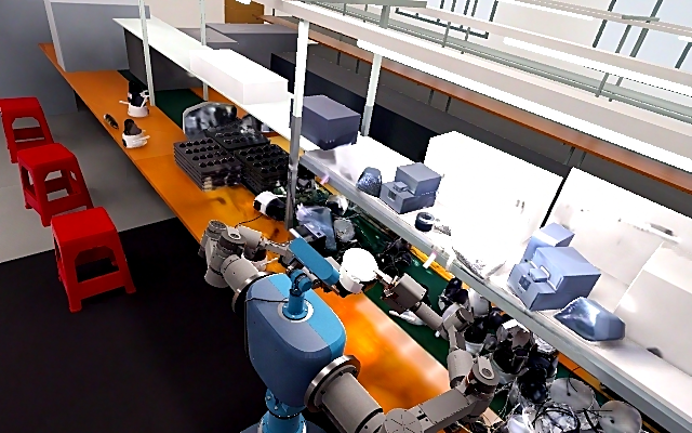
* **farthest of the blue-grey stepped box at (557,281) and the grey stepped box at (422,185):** grey stepped box
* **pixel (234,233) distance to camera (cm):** 136.7
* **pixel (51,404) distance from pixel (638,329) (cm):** 241.4
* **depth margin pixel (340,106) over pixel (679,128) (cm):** 127.2
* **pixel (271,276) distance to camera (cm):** 117.8
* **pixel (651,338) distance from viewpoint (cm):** 112.6
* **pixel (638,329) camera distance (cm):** 114.4
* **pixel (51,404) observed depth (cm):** 198.5
